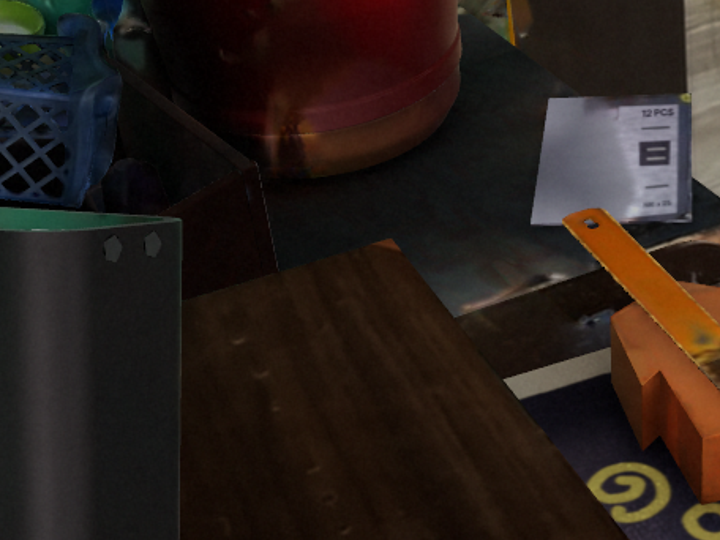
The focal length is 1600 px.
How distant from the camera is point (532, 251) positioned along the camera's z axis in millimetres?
897

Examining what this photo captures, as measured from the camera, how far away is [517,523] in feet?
1.65

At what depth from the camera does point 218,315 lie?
2.059 ft

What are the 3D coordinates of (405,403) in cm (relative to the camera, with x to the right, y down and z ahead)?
(1.6, 4.7, 56.3)

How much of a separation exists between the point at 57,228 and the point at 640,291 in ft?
1.64

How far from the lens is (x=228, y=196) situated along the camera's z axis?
0.80 m

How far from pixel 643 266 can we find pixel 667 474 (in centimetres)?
11.9

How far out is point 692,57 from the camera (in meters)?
1.60

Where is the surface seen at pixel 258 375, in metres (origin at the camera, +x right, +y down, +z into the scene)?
(-0.037, 0.039, 0.590)

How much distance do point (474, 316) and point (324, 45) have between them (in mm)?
197

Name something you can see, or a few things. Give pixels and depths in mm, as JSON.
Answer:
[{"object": "small blue plastic basket", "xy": [87, 89], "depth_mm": 804}, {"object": "flat rectangular packet", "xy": [638, 157], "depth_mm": 964}]

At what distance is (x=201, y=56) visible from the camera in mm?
956

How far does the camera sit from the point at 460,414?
0.55 m

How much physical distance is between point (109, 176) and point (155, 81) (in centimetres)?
15.0

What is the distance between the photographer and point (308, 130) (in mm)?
964
